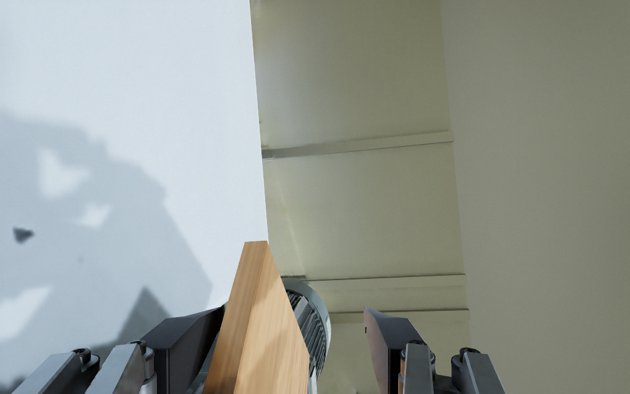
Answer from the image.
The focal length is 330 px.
distant one of pixel (42, 379), the tan board near (267, 361)	The tan board near (267, 361)
pixel (112, 391) camera depth	6 cm
distance from camera to pixel (387, 329)	11 cm
Euclidean the tan board near (267, 361)–pixel (42, 379)	9 cm
pixel (227, 381) distance from lens	11 cm
